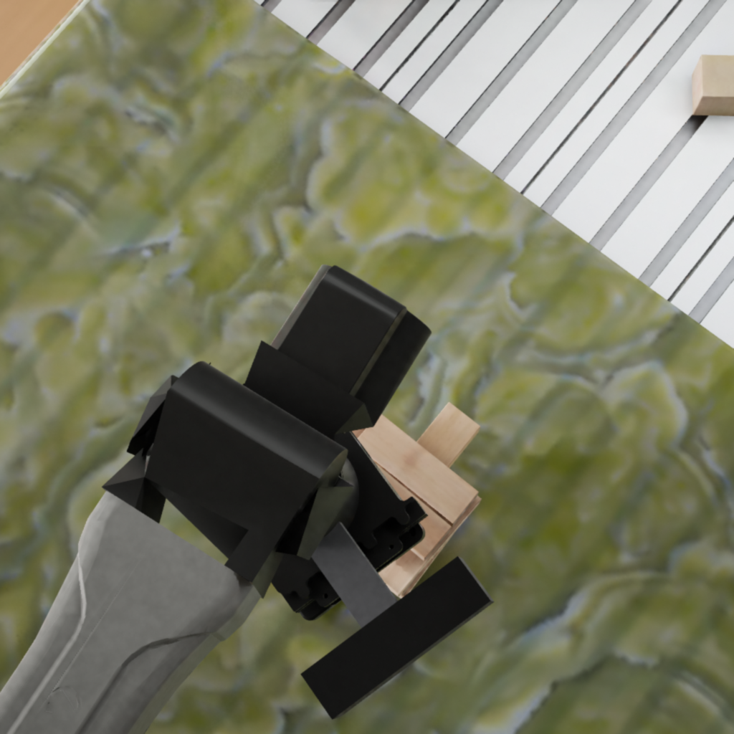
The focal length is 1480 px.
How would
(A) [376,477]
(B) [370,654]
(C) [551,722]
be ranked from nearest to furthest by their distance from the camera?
1. (B) [370,654]
2. (A) [376,477]
3. (C) [551,722]

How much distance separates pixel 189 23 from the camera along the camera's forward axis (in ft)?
3.32

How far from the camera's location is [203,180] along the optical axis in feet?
3.23

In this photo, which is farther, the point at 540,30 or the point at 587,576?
the point at 540,30

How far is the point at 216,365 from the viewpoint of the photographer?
95.5cm

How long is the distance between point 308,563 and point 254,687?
0.712ft

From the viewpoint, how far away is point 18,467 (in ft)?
3.08

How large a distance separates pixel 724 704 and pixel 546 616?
4.68 inches

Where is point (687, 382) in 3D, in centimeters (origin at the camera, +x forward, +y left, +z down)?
(95.0, -20.6, 1.0)

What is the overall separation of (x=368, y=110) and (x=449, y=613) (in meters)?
0.43

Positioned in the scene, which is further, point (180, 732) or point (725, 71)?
point (725, 71)

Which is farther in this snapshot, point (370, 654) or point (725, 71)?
point (725, 71)

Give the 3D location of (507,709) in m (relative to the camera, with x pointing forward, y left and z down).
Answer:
(0.901, -0.085, 0.209)

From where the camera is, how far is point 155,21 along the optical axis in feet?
3.32

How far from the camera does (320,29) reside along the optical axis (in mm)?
1024

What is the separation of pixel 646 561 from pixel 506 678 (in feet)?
0.37

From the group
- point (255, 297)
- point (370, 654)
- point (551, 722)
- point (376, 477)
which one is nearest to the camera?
point (370, 654)

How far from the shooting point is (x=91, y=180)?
3.234ft

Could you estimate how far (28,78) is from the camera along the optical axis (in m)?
1.00

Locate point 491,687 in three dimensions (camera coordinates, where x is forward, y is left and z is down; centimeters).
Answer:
(90.4, -7.6, 19.5)

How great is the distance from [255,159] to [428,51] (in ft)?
0.46

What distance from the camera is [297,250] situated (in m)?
0.97

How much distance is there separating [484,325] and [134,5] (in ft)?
1.07
